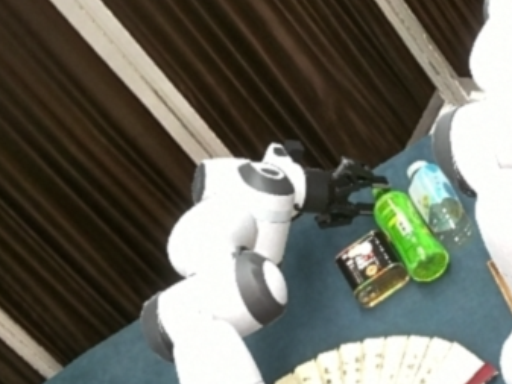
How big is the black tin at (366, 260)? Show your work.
Physical size ≈ 10.3 cm
Endpoints: (354, 242), (389, 294)
Apparent size = √((389 − 354)² + (294 − 242)²) = 63 px
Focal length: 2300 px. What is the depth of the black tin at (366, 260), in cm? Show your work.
Distance from the camera = focal length × physical size ÷ apparent size = 2300 × 10.3 ÷ 63 = 376.0 cm
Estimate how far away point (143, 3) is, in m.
3.936
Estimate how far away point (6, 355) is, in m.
4.266
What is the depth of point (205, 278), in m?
3.254
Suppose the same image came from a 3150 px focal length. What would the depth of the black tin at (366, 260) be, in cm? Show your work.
Distance from the camera = focal length × physical size ÷ apparent size = 3150 × 10.3 ÷ 63 = 515.0 cm
